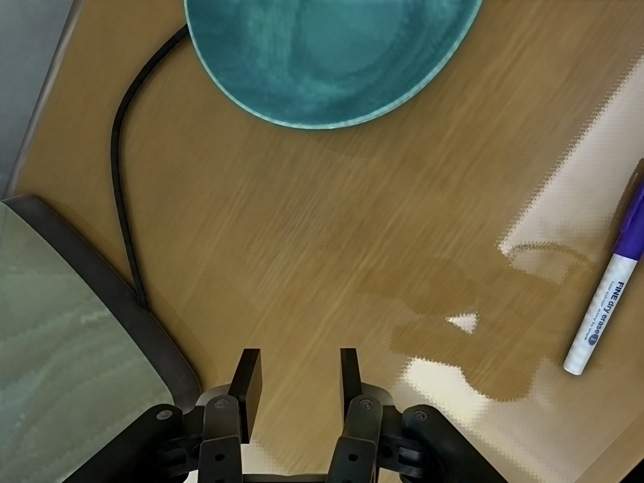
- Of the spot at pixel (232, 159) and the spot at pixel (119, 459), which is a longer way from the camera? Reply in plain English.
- Of the two, the spot at pixel (232, 159) and the spot at pixel (119, 459), the farther is the spot at pixel (232, 159).
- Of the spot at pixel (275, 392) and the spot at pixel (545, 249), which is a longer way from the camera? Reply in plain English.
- Of the two, the spot at pixel (275, 392) and the spot at pixel (545, 249), the farther is the spot at pixel (275, 392).
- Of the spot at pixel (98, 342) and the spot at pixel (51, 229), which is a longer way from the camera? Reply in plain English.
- Of the two, the spot at pixel (98, 342) and the spot at pixel (51, 229), the farther is the spot at pixel (51, 229).
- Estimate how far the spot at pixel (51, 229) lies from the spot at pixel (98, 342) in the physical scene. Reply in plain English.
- The straight-line distance between the spot at pixel (98, 342) and the spot at pixel (51, 229) is 0.126 m.
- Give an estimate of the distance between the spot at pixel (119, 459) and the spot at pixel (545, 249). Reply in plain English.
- A straight line from the spot at pixel (119, 459) to the spot at pixel (545, 249) would be 0.245 m long.
